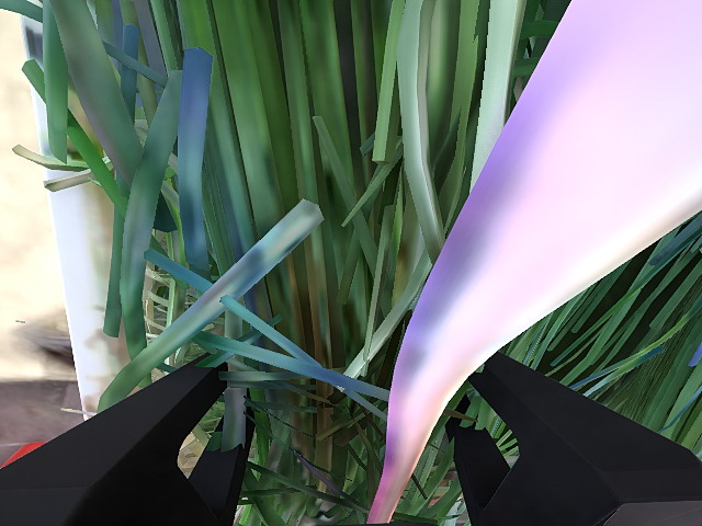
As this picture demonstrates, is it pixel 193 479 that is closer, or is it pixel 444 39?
pixel 444 39

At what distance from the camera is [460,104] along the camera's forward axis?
0.03 meters

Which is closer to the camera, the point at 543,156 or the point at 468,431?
the point at 543,156

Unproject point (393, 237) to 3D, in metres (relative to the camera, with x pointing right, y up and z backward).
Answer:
(0.011, 0.007, -0.065)

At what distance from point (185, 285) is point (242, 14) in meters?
0.07

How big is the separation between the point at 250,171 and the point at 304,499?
12.6 centimetres

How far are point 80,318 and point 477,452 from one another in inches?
6.97

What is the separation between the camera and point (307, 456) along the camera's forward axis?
3.66 inches

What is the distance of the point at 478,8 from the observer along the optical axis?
30 mm

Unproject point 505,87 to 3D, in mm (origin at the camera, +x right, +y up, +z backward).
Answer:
(17, 20, -29)

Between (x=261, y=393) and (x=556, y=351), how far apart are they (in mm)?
217

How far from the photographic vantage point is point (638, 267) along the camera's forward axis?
163 mm

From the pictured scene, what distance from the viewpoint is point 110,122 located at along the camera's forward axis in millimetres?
50

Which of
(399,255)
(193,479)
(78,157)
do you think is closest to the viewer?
(399,255)

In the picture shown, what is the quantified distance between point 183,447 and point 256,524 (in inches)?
2.11

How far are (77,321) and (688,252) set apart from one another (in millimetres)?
331

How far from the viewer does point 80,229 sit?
0.374 ft

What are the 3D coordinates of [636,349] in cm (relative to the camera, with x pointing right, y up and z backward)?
(19.3, -5.8, -17.2)

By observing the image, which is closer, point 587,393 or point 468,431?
point 468,431

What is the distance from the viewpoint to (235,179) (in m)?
0.06

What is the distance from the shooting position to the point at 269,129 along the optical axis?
60 mm

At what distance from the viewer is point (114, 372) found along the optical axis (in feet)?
0.41

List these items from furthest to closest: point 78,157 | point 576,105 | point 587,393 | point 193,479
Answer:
point 587,393 → point 78,157 → point 193,479 → point 576,105
